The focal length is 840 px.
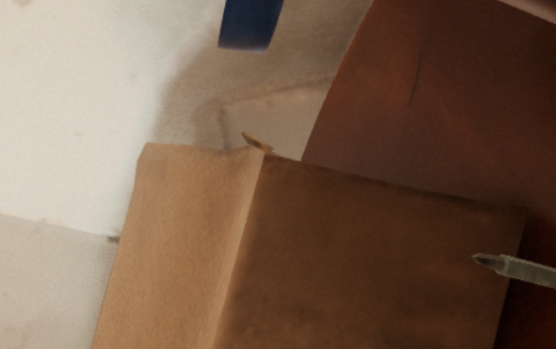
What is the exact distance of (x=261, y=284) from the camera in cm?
28.1

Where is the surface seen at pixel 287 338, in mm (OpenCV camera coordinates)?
(3, 54, 286)

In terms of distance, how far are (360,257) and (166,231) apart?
9.4 cm

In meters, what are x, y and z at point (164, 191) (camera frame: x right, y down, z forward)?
(-0.048, 0.007, 0.362)

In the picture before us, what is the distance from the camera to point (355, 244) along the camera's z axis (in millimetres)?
291

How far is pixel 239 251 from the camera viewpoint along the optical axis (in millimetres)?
278

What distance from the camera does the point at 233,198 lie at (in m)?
0.30

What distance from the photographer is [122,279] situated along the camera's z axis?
38.2 cm

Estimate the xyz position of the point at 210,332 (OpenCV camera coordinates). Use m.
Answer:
(-0.022, 0.052, 0.285)

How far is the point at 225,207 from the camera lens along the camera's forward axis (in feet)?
0.99

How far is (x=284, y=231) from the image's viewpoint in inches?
11.10

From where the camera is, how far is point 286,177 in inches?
11.05

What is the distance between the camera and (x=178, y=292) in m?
0.32
